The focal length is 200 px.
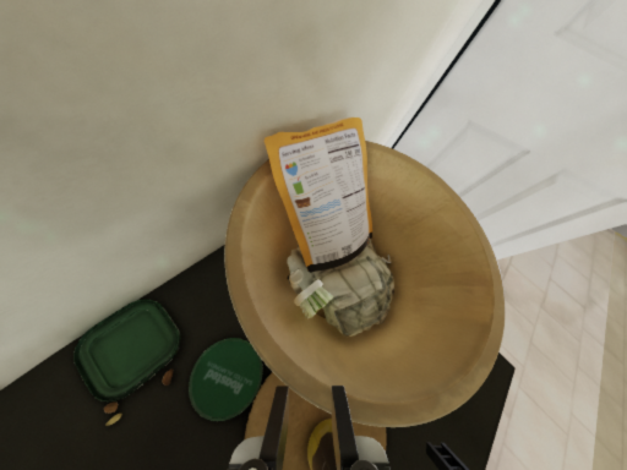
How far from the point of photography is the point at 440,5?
0.249m

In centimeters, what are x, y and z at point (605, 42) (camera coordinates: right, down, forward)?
(57.0, -37.6, 38.5)

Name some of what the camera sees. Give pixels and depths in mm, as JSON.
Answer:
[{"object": "green square lid", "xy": [120, 371], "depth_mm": 237}, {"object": "green disc", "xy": [225, 380], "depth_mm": 253}, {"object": "scrub brush", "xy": [316, 298], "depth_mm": 213}]

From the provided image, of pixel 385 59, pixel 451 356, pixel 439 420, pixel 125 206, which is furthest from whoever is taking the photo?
pixel 439 420

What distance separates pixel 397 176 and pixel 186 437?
1.406ft

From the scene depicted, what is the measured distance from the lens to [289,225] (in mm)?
306

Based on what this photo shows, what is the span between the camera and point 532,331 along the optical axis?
4.133ft

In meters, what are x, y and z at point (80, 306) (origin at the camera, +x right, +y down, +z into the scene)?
(-0.244, 0.075, 0.207)

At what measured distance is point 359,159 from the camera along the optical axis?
26.6 centimetres

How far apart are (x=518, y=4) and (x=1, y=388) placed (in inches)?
38.54

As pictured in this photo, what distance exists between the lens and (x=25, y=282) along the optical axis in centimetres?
14.9

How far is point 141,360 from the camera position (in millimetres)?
245

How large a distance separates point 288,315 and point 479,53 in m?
0.692

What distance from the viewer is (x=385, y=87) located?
30.9 centimetres

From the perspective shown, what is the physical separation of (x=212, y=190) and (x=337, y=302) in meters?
0.212

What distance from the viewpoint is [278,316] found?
211 millimetres

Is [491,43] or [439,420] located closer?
[439,420]

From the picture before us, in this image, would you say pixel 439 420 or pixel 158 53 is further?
pixel 439 420
